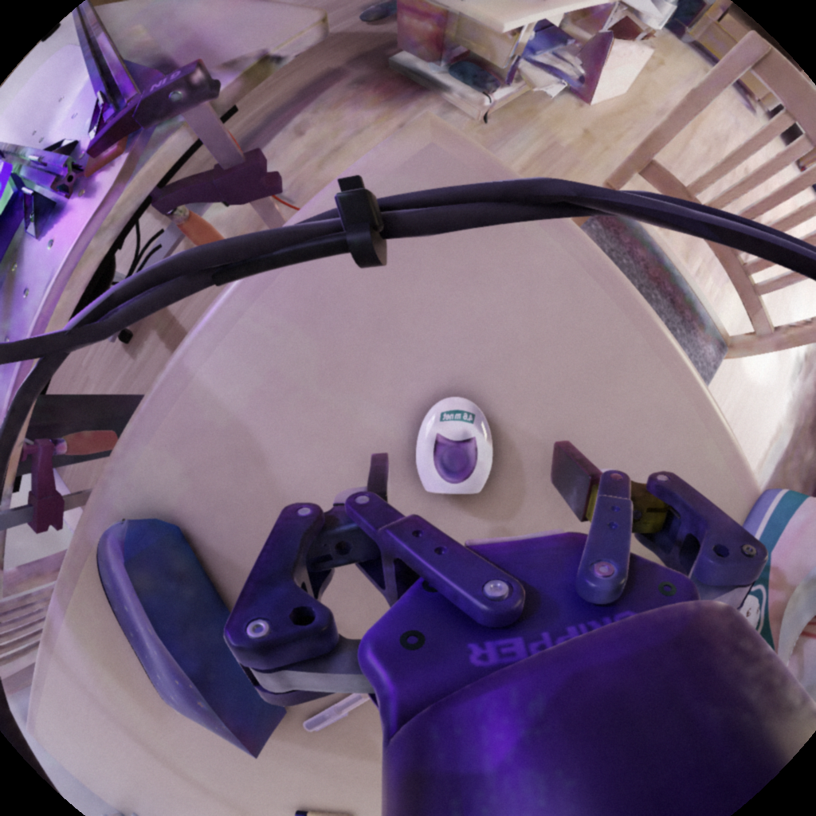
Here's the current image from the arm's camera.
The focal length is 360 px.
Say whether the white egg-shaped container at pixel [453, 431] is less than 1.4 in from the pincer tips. Yes
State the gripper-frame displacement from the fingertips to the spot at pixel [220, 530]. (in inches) Left 5.9 in; down 2.4 in; forward 0.8 in
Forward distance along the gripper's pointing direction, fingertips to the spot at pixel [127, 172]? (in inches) Approximately 1.3 in
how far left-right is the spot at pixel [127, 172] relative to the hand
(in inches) Left 8.2 in
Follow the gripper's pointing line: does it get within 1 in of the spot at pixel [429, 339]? No
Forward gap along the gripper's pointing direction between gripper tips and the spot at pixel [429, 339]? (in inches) Approximately 1.9 in
